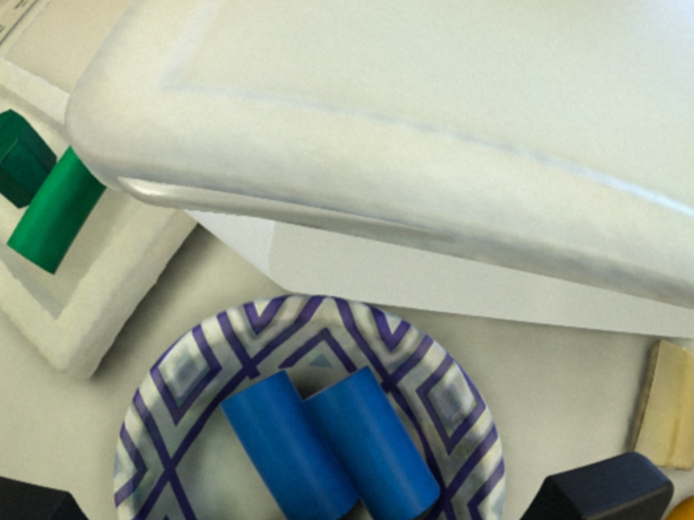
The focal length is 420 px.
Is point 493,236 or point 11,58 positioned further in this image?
point 11,58

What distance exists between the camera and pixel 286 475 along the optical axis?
13.2 centimetres

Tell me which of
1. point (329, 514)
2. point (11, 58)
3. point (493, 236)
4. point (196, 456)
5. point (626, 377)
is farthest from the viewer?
point (11, 58)

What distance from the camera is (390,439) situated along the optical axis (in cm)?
13.9

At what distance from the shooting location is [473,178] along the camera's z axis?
7.4cm

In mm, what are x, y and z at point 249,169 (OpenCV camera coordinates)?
(-17, -16, 70)

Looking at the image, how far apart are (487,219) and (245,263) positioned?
0.141m

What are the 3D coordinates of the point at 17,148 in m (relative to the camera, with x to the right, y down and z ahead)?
(-0.159, -0.056, 0.151)

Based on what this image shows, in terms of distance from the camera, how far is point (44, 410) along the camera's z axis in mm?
157

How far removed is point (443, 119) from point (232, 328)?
0.338 feet

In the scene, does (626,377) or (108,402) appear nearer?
(108,402)

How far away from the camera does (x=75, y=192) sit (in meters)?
0.160

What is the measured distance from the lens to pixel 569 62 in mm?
93

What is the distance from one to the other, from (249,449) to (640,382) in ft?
0.682

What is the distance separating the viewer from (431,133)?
7.7cm

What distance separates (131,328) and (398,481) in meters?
0.137

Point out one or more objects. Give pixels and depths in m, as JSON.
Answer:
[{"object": "green cylinder", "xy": [52, 200], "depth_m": 0.153}, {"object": "beige flat block", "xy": [676, 436], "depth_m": 0.170}, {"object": "green block", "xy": [1, 157], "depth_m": 0.146}, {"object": "blue cylinder", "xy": [315, 475], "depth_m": 0.134}]

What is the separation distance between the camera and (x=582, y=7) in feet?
0.344
